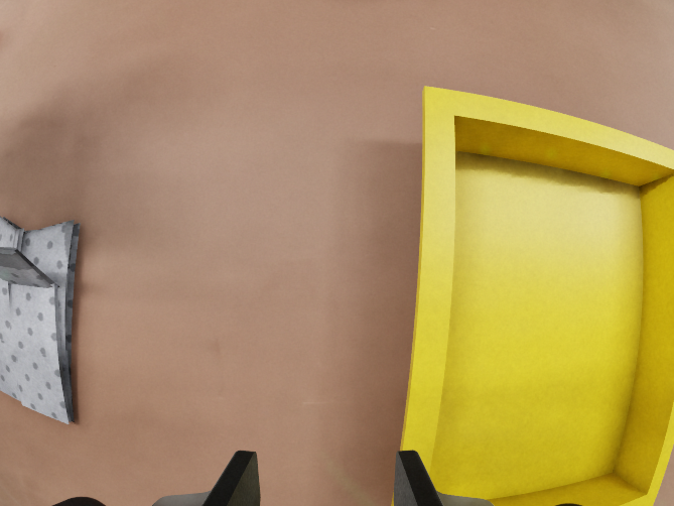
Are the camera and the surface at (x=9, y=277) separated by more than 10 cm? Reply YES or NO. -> YES
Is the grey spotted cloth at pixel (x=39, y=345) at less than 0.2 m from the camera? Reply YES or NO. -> NO
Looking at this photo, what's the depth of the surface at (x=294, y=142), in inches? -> 11.9 in
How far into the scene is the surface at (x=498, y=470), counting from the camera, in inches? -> 10.6 in
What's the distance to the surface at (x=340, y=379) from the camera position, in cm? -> 28.5 cm
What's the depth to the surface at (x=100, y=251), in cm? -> 29.5 cm
